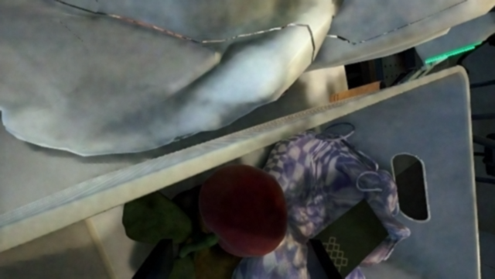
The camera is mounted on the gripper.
Query: Is it a move to the right to line the TCP up with the spot at <205, 187>?
Result: Nope.
Query: Determine if the end effector, advanced 24 mm along its pointing direction, would still be short of the spot at <358, 237>.
Result: Yep.
Query: If I wanted my jaws lined up with the spot at <272, 172>, how far would I slide sideways, in millimetres?
Result: For the spot at <272, 172>: 41 mm right.
